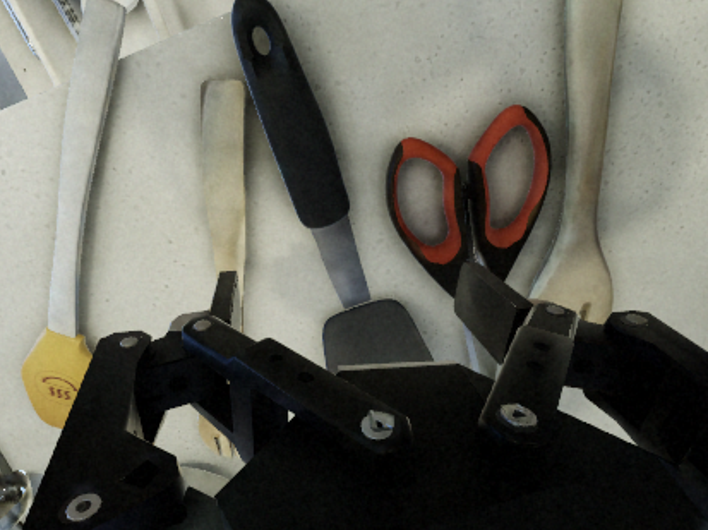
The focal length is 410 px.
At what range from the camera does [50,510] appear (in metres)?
0.054

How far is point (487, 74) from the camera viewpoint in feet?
0.804

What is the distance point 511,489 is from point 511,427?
1.0 cm

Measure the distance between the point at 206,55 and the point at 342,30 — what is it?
7.2 centimetres

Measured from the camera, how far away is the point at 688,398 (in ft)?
0.343

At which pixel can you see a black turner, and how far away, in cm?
[316, 204], 24.6 cm

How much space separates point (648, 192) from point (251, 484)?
0.304 m

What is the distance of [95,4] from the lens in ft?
0.641

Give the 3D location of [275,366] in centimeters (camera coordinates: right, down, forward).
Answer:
(-1.8, 2.2, 8.6)

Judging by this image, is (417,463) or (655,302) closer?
(417,463)

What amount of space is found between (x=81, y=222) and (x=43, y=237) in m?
0.041

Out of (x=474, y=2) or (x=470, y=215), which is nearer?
(x=474, y=2)

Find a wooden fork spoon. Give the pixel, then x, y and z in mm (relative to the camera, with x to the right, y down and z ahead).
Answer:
(215,112), at (-78, -83, 222)

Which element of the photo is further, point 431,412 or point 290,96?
point 290,96

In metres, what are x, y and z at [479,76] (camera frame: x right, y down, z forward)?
(0.063, -0.100, 0.245)

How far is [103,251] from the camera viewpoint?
0.251 meters

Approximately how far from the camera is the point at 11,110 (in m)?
0.209

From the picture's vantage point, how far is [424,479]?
71 mm

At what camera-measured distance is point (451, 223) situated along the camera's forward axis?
0.871 ft
